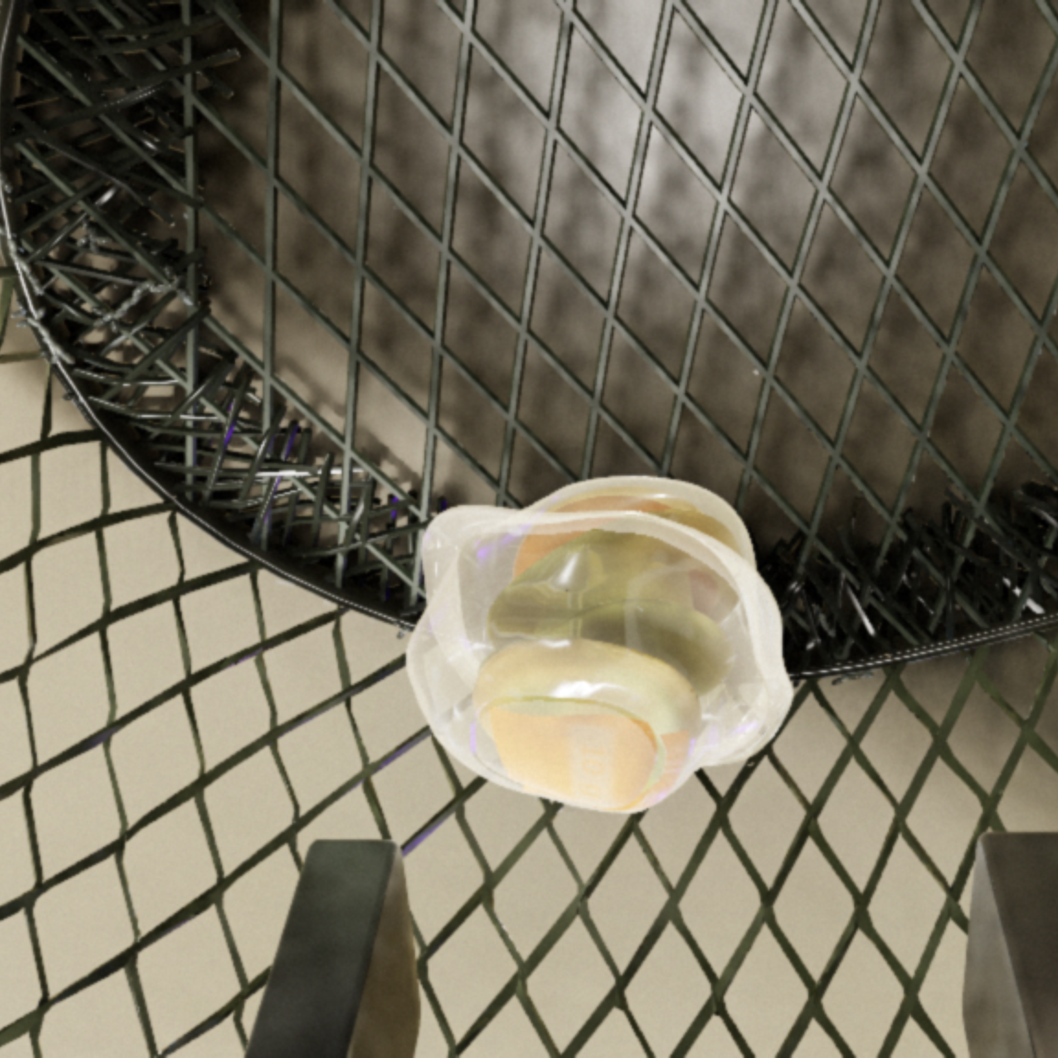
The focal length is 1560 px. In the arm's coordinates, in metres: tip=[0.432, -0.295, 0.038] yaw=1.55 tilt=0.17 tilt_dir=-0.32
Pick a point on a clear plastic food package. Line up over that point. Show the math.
Clear plastic food package: at (671, 647)
Where the gripper would land: (705, 684)
Gap right in the picture ≈ -0.003 m
Gap up in the picture ≈ 0.006 m
Picture right, in the arm's axes = (cos(yaw), sin(yaw)) = (cos(1.55), sin(1.55)) = (0.021, 1.000)
Picture up, in the arm's axes = (-sin(yaw), cos(yaw)) = (-1.000, 0.021)
Move = gap right × picture right + gap up × picture up = -0.003 × (0.021, 1.000) + 0.006 × (-1.000, 0.021) = (-0.006, -0.003) m
Goal = tip + move = (0.432, -0.295) + (-0.006, -0.003) = (0.426, -0.298) m
Length of the move = √((-0.006)² + (-0.003)²) = 0.007 m
Lined up to begin with (within 0.02 m)? 0.007 < 0.02, so yes
